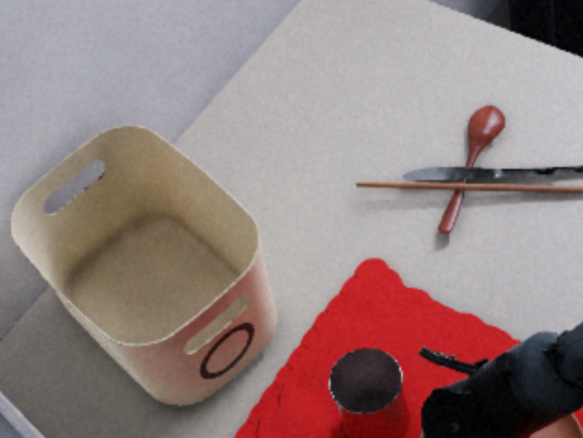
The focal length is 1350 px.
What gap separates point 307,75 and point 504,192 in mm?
285

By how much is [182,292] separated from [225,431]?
6.63 inches

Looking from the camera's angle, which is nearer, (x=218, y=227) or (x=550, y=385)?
(x=550, y=385)

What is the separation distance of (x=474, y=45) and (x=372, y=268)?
1.043 feet

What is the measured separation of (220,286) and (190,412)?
14.2 centimetres

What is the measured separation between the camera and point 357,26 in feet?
5.20

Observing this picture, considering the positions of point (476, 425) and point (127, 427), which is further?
point (127, 427)

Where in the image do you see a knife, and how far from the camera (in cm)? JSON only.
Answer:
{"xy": [450, 171], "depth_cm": 142.4}

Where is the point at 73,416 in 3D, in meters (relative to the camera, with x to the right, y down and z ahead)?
(-0.215, 0.194, 1.348)

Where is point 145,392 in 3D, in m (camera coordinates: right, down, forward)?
(-0.144, 0.171, 1.348)

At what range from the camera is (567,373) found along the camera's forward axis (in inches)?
34.61

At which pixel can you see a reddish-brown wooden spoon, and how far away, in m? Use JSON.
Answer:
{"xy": [479, 132], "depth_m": 1.442}

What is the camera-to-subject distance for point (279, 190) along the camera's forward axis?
57.64 inches

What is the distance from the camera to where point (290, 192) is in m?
1.46

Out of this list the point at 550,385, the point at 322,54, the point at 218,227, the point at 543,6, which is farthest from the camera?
the point at 543,6

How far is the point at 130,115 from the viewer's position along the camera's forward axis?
4.742 feet

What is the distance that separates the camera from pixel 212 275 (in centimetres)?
141.1

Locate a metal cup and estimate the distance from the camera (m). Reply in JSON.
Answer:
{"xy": [364, 381], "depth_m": 1.272}

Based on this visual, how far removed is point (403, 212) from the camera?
1.42m

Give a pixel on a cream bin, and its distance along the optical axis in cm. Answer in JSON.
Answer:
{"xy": [207, 318], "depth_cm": 123.0}

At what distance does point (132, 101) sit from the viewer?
1.44 metres
